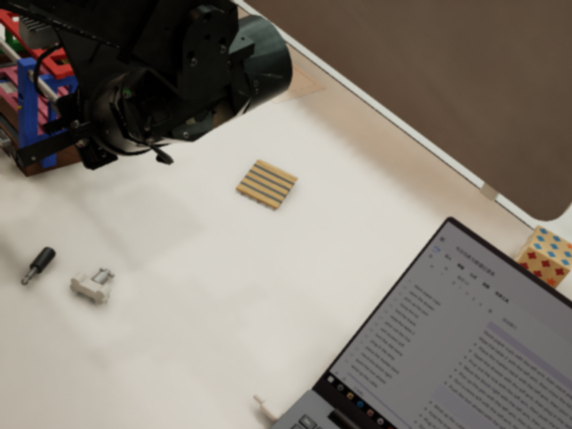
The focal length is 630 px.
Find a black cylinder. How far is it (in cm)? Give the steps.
Pixel: (40, 260)
Opposite edges: (22, 284), (52, 248)
Span in pixels = √((52 - 22)² + (284 - 248)²) = 47 px
Physical span ≈ 4.6 cm
Distance = focal length · physical span / span in pixels = 630 · 4.6 / 47 = 61.7 cm
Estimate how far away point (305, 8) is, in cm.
102.0
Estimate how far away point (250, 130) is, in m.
0.87
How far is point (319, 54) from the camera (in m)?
1.04
